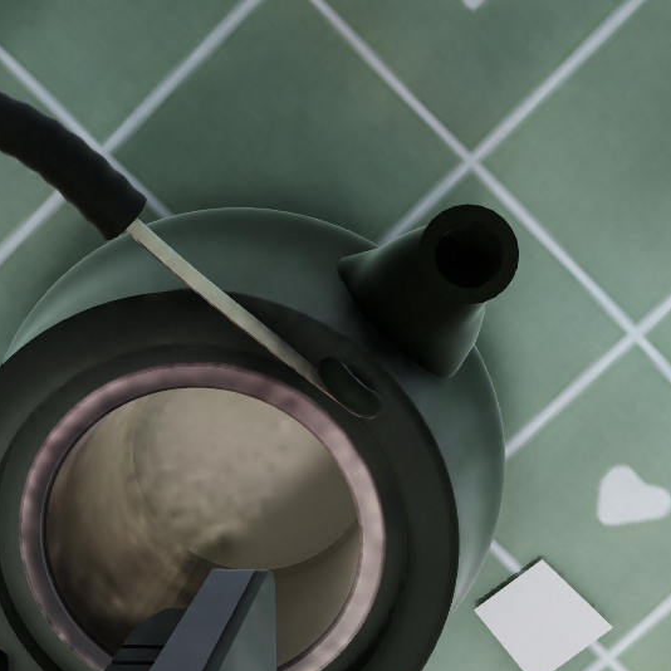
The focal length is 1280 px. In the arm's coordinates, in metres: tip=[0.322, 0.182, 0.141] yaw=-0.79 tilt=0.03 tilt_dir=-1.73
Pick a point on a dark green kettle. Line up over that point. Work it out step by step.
Dark green kettle: at (323, 365)
Going straight down, the gripper lands at: (474, 486)
Error right in the picture ≈ -0.022 m
Error up in the picture ≈ 0.026 m
Picture right, in the arm's axes = (cos(yaw), sin(yaw)) = (cos(-0.79), sin(-0.79)) = (0.704, -0.710)
Picture up, in the arm's axes = (-sin(yaw), cos(yaw)) = (0.710, 0.704)
Move = error right × picture right + error up × picture up = -0.022 × (0.704, -0.710) + 0.026 × (0.710, 0.704) = (0.003, 0.034) m
Target = tip + move = (0.322, 0.182) + (0.003, 0.034) = (0.325, 0.216) m
Length of the move = √(0.003² + 0.034²) = 0.034 m
Lined up before the move (within 0.02 m)? 0.034 ≥ 0.02, so no
